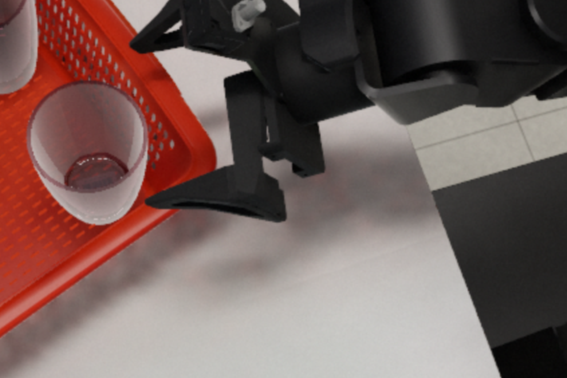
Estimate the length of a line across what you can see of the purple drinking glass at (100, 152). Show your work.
Real span ≈ 7.4 cm
Edge pixels: (28, 152), (147, 152)
Apparent span = 147 - 28 = 119 px
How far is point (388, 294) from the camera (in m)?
0.706
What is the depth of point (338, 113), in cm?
50.6
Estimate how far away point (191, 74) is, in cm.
74.0
